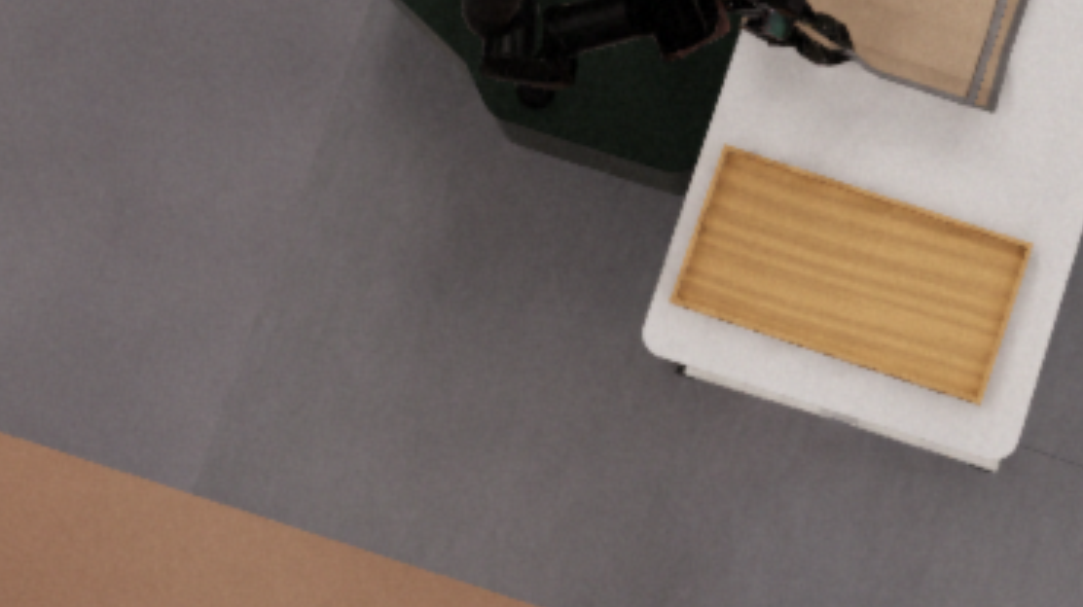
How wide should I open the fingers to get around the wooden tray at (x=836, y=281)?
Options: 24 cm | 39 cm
24 cm

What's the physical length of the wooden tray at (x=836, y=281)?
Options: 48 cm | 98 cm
48 cm

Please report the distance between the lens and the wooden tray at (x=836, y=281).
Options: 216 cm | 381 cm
381 cm

